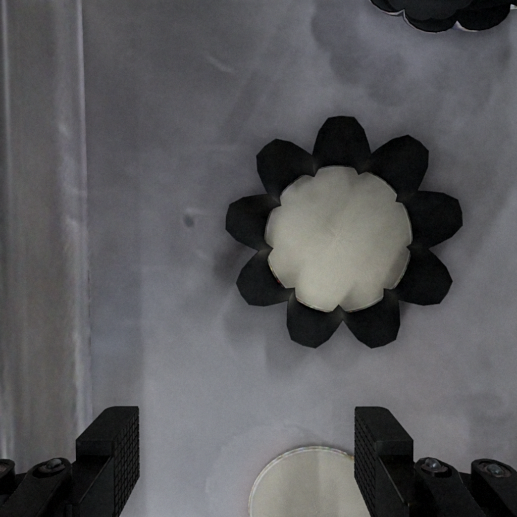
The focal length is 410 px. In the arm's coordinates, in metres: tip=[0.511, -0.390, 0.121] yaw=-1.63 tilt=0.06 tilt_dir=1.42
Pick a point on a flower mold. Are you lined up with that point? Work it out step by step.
Flower mold: pixel (411, 159)
Spot straight below the gripper: (258, 385)
Offset right in the image ≈ 0.046 m
Offset up in the image ≈ 0.074 m
Image right, in the arm's axes = (cos(yaw), sin(yaw)) = (cos(-1.63), sin(-1.63)) = (-0.059, -0.998)
Image up, in the arm's axes = (-sin(yaw), cos(yaw)) = (0.998, -0.059)
Move = offset right × image right + offset up × image up = 0.046 × (-0.059, -0.998) + 0.074 × (0.998, -0.059) = (0.071, -0.050) m
Goal = tip + move = (0.511, -0.390) + (0.071, -0.050) = (0.582, -0.440) m
Distance to move = √(0.071² + (-0.050)²) = 0.087 m
Lined up (within 0.02 m)? 0.087 ≥ 0.02, so no
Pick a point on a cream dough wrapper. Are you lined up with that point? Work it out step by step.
Cream dough wrapper: pixel (358, 234)
Spot straight below the gripper: (258, 385)
Offset right in the image ≈ 0.032 m
Offset up in the image ≈ 0.052 m
Image right, in the arm's axes = (cos(yaw), sin(yaw)) = (cos(-1.63), sin(-1.63)) = (-0.059, -0.998)
Image up, in the arm's axes = (-sin(yaw), cos(yaw)) = (0.998, -0.059)
Move = offset right × image right + offset up × image up = 0.032 × (-0.059, -0.998) + 0.052 × (0.998, -0.059) = (0.050, -0.035) m
Goal = tip + move = (0.511, -0.390) + (0.050, -0.035) = (0.561, -0.425) m
Distance to move = √(0.050² + (-0.035)²) = 0.061 m
Lined up (within 0.02 m)? 0.061 ≥ 0.02, so no
